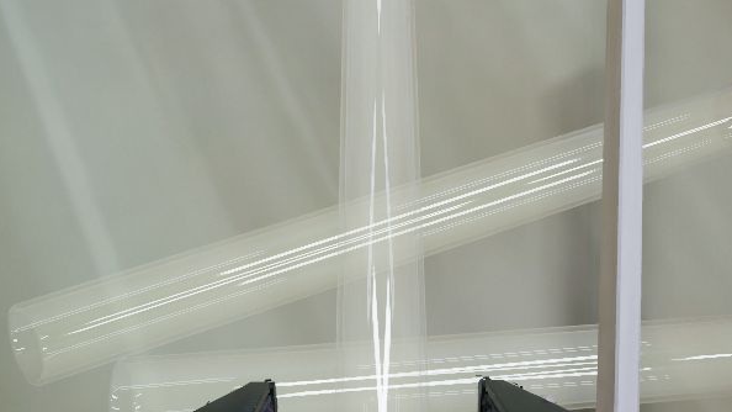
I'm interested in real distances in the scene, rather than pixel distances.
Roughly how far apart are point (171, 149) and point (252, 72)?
24mm

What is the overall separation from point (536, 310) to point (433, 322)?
20 mm

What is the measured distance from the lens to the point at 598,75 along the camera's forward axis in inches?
6.57

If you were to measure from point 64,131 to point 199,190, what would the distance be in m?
0.032

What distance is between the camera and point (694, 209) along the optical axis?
0.509 feet

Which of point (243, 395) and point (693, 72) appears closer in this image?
point (243, 395)

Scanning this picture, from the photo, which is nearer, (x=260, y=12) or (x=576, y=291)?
(x=576, y=291)

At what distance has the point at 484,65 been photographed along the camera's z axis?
168mm

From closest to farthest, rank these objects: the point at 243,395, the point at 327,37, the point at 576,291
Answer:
the point at 243,395 < the point at 576,291 < the point at 327,37

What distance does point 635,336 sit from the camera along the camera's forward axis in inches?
4.72

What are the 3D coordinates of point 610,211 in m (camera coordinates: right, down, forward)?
(0.041, 0.001, 0.130)

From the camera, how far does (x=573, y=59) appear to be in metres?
0.168

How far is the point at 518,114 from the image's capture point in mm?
163

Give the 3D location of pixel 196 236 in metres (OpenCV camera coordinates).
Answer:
(-0.033, 0.006, 0.153)

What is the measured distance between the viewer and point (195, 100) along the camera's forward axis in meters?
0.164

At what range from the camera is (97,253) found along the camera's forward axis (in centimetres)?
15.1

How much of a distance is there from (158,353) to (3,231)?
4.1 centimetres
